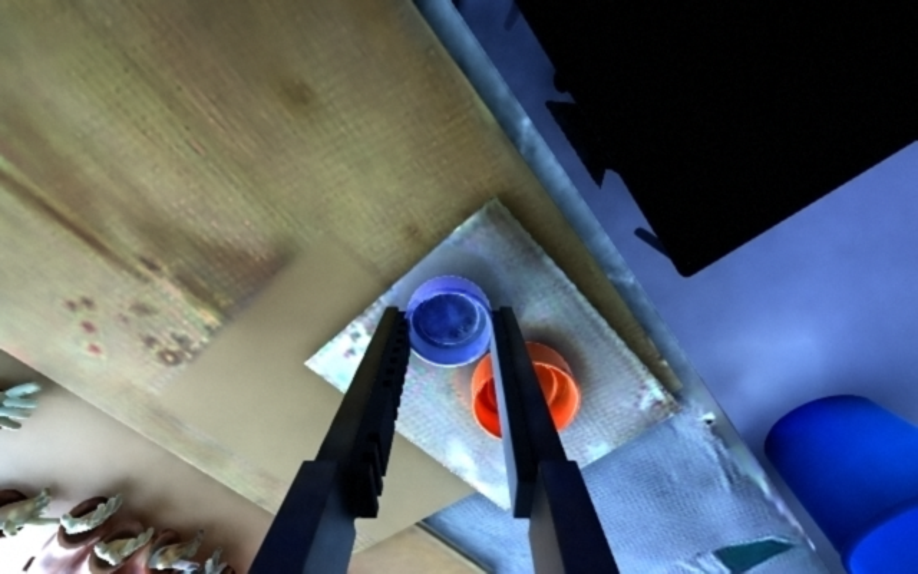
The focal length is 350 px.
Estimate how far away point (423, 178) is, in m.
0.10
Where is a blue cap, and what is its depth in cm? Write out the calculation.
Pixel: (453, 332)
Edge pixels: (441, 276), (457, 365)
Apparent size = √((457 − 441)² + (365 − 276)²) = 90 px
Real size ≈ 2.8 cm
Distance = focal length × real size / apparent size = 350 × 2.8 / 90 = 10.9 cm
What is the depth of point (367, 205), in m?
0.11
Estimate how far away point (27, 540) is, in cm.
19.0
